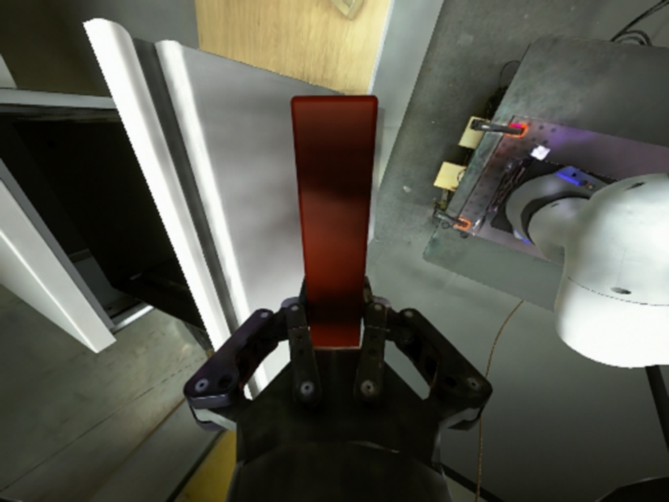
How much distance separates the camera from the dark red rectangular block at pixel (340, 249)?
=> Around 13.5 cm.
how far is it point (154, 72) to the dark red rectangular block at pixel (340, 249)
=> Around 15.9 cm.
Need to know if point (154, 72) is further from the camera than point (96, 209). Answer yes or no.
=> No.
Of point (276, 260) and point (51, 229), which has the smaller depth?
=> Point (276, 260).
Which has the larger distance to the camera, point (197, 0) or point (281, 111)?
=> Point (197, 0).
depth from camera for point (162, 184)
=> Around 14.2 cm.
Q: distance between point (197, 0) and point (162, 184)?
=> Around 99.6 cm.
